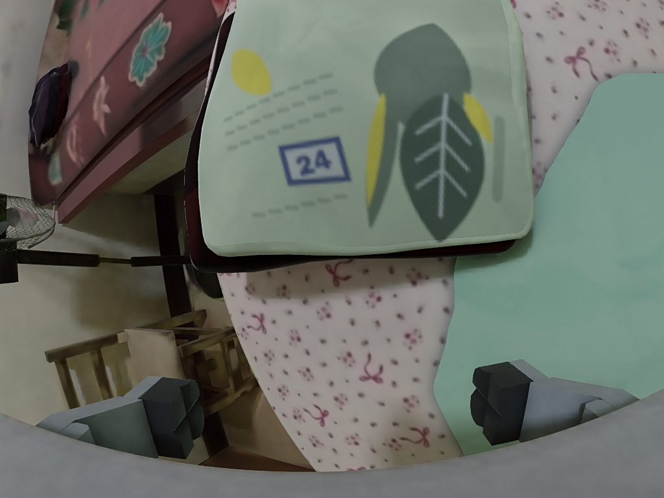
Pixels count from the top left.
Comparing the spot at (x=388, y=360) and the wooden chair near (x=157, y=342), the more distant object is the wooden chair near (x=157, y=342).
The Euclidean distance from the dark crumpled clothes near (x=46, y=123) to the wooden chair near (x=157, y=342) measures 86.8cm.
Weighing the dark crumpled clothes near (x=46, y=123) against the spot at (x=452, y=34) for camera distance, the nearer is the spot at (x=452, y=34).
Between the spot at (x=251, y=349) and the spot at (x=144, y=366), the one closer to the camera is the spot at (x=251, y=349).
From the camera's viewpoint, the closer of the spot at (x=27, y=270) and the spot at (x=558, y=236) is the spot at (x=558, y=236).
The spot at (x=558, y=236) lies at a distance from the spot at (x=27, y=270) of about 148.0cm.
